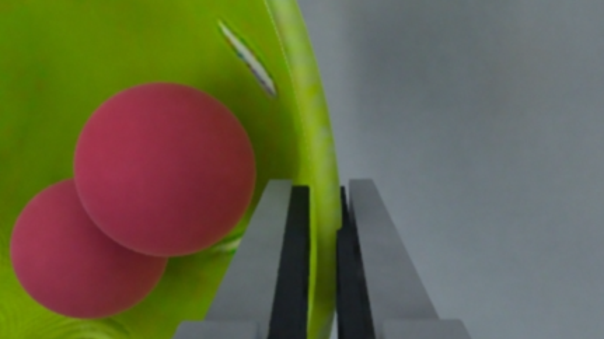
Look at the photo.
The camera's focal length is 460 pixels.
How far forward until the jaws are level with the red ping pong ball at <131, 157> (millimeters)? 8 mm.
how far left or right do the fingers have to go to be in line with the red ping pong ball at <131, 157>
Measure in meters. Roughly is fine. For the red ping pong ball at <131, 157>: 0.04 m to the left.
